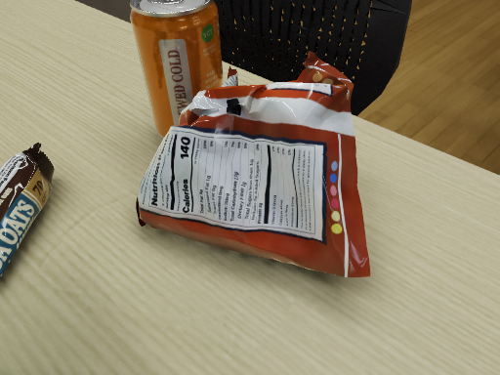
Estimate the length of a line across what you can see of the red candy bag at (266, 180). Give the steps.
Physical size ~ 9.8 cm
Endpoints: (249, 254), (291, 81)
Size in the image = sqrt((291 - 249)**2 + (254 - 81)**2) = 178 px
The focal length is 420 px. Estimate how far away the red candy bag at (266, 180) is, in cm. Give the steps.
Depth = focal length * physical size / size in the image = 420 * 9.8 / 178 = 23.1 cm
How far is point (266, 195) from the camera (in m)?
0.232
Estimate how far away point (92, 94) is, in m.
0.389
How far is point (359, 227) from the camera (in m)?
0.221
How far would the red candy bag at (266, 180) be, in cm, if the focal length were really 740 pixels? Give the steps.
Depth = focal length * physical size / size in the image = 740 * 9.8 / 178 = 40.7 cm
